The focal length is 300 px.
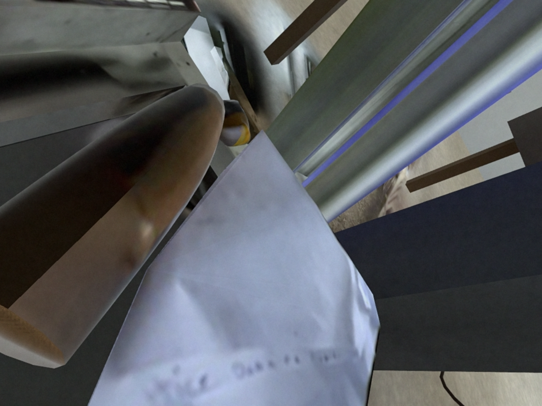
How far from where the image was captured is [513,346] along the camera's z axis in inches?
10.65

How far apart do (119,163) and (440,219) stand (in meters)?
0.320

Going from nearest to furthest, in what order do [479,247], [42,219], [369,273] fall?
[42,219]
[479,247]
[369,273]

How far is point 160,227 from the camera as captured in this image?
0.105 meters

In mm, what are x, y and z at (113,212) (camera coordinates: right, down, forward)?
(-46, 3, 87)

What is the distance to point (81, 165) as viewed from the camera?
93 millimetres

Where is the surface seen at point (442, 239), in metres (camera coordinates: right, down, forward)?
(0.169, 0.036, 0.298)

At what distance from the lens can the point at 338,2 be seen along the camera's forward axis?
115.0 centimetres

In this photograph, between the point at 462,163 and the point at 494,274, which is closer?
the point at 494,274

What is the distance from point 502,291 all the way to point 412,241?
96mm

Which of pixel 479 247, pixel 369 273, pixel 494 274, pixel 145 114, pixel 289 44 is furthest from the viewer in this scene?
pixel 289 44

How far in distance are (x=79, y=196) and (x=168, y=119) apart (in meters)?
0.054

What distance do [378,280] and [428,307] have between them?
52 millimetres

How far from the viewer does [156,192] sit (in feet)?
0.337

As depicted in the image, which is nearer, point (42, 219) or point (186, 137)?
point (42, 219)

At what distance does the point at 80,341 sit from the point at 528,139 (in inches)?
71.10

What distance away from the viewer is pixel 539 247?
230 millimetres

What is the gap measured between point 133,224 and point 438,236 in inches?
11.83

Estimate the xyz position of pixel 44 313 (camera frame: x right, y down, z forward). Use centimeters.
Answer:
(-5.1, 2.5, 6.8)

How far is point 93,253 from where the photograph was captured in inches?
3.14

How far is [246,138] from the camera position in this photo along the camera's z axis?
0.212 meters

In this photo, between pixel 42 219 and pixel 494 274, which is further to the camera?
pixel 494 274

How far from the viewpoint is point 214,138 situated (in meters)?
0.152
